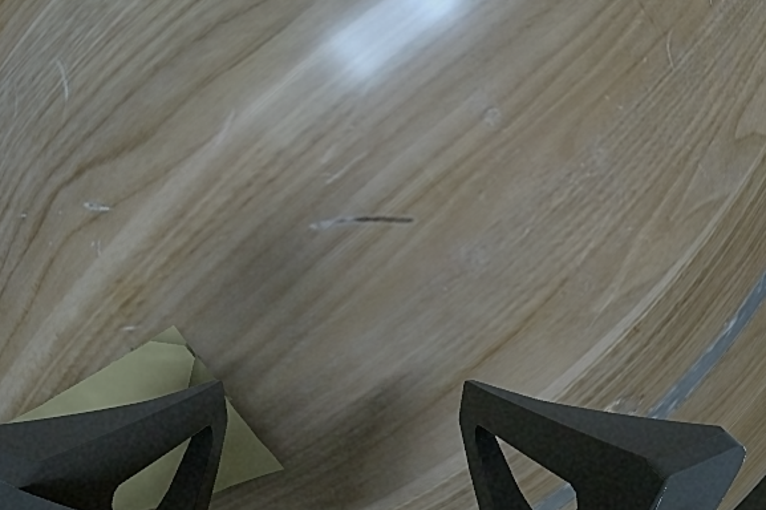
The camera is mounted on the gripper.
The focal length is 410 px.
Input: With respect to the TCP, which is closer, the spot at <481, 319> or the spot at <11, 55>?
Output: spot at <481, 319>
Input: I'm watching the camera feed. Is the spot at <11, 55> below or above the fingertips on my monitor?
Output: above
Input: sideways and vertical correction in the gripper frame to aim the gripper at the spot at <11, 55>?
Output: left 6.1 inches, up 4.9 inches
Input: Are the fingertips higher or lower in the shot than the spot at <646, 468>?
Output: higher
